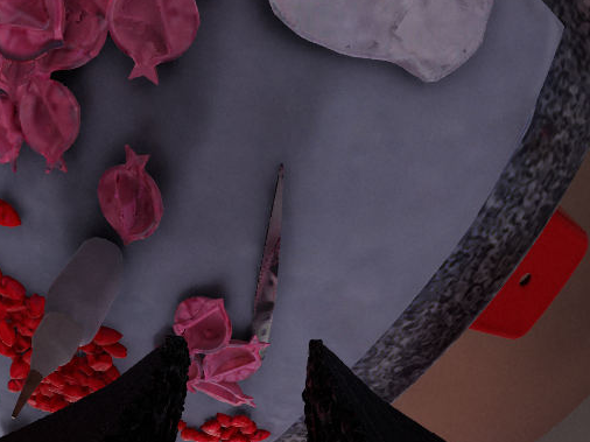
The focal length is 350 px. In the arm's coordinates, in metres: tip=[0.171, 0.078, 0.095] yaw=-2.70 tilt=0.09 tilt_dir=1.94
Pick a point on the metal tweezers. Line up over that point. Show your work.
Metal tweezers: pixel (262, 304)
Where the gripper would land: (253, 238)
Gap right in the image ≈ 0.006 m
Gap up in the image ≈ -0.035 m
Image right, in the arm's axes = (cos(yaw), sin(yaw)) = (cos(-2.70), sin(-2.70)) = (-0.904, -0.427)
Image up, in the arm's axes = (-sin(yaw), cos(yaw)) = (0.427, -0.904)
Move = gap right × image right + gap up × image up = 0.006 × (-0.904, -0.427) + (-0.035) × (0.427, -0.904) = (-0.020, 0.029) m
New position = tip + move = (0.171, 0.078) + (-0.020, 0.029) = (0.151, 0.107) m
Distance to move = √((-0.020)² + 0.029²) = 0.035 m
Lined up already (within 0.02 m)? 0.035 ≥ 0.02, so no
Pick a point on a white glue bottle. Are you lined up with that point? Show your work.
White glue bottle: pixel (103, 273)
Where the gripper would land: (253, 238)
Gap right in the image ≈ -0.063 m
Gap up in the image ≈ -0.008 m
Image right, in the arm's axes = (cos(yaw), sin(yaw)) = (cos(-2.70), sin(-2.70)) = (-0.904, -0.427)
Image up, in the arm's axes = (-sin(yaw), cos(yaw)) = (0.427, -0.904)
Move = gap right × image right + gap up × image up = -0.063 × (-0.904, -0.427) + (-0.008) × (0.427, -0.904) = (0.054, 0.034) m
New position = tip + move = (0.171, 0.078) + (0.054, 0.034) = (0.225, 0.112) m
Distance to move = √(0.054² + 0.034²) = 0.064 m
Lined up (within 0.02 m)? 0.064 ≥ 0.02, so no
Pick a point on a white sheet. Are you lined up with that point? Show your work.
White sheet: pixel (430, 12)
Where the gripper would land: (253, 238)
Gap right in the image ≈ 0.063 m
Gap up in the image ≈ 0.104 m
Image right, in the arm's axes = (cos(yaw), sin(yaw)) = (cos(-2.70), sin(-2.70)) = (-0.904, -0.427)
Image up, in the arm's axes = (-sin(yaw), cos(yaw)) = (0.427, -0.904)
Move = gap right × image right + gap up × image up = 0.063 × (-0.904, -0.427) + 0.104 × (0.427, -0.904) = (-0.013, -0.121) m
New position = tip + move = (0.171, 0.078) + (-0.013, -0.121) = (0.158, -0.043) m
Distance to move = √((-0.013)² + (-0.121)²) = 0.122 m
Lined up (within 0.02 m)? 0.122 ≥ 0.02, so no
